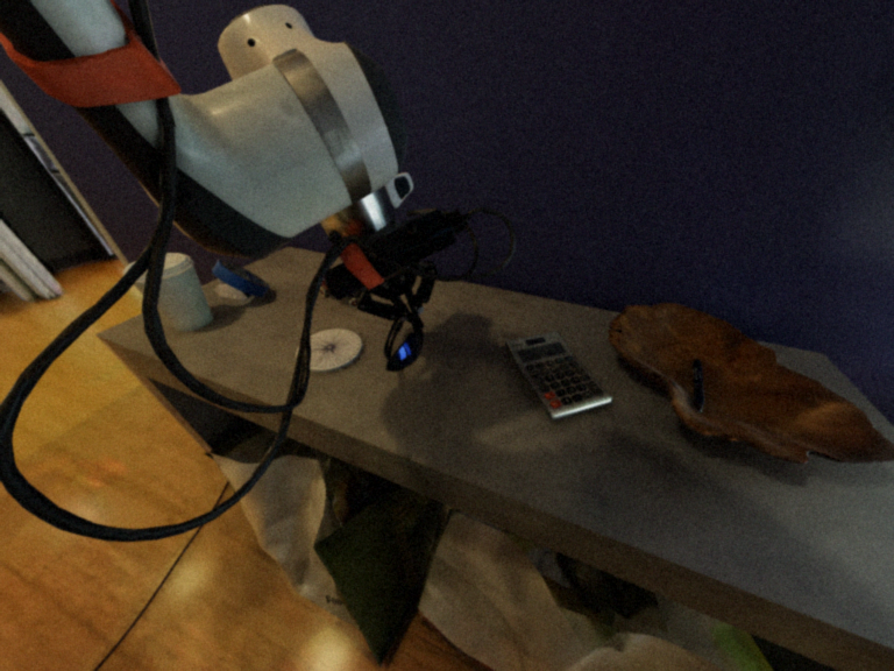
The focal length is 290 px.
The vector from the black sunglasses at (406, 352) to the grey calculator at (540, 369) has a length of 20 cm.
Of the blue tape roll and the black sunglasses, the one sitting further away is the blue tape roll.
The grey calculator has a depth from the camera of 44 cm.
